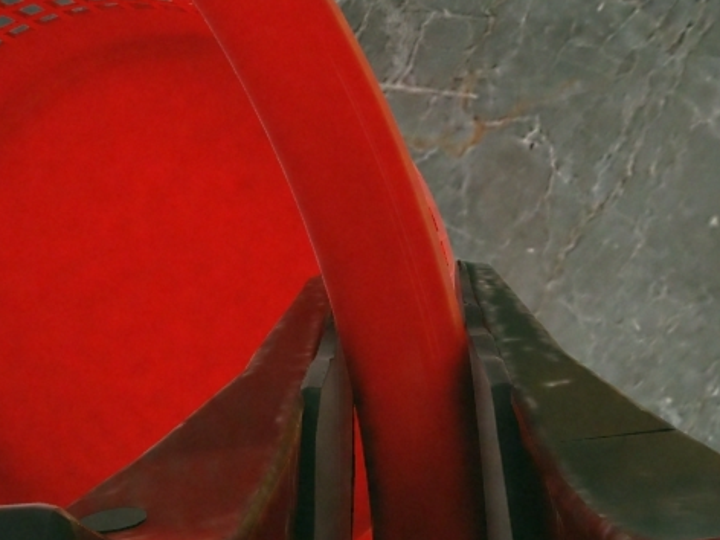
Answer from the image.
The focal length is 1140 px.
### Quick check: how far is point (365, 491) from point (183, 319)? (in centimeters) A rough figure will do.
Approximately 8 centimeters

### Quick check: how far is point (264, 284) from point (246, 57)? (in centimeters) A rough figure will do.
Approximately 23 centimeters

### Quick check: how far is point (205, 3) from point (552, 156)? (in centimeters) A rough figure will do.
Approximately 29 centimeters

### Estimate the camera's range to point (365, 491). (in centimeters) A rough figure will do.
Approximately 35 centimeters

